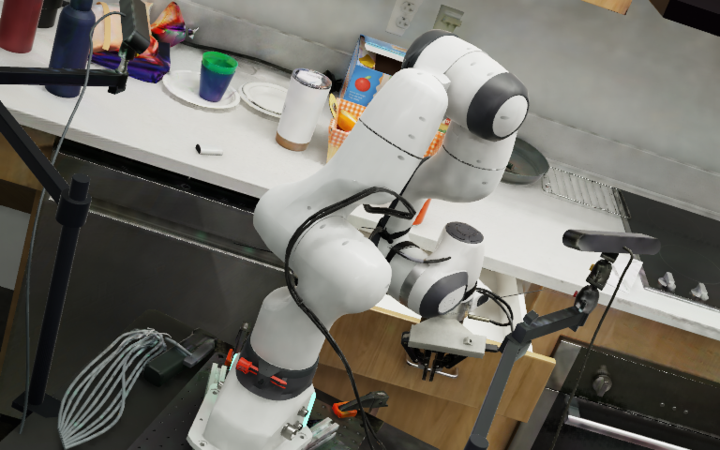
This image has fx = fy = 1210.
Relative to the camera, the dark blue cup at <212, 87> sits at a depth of 8.8 ft.
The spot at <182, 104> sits 8.7 ft from the camera.
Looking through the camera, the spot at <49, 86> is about 8.2 ft away.
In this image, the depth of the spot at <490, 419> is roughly 5.3 ft.
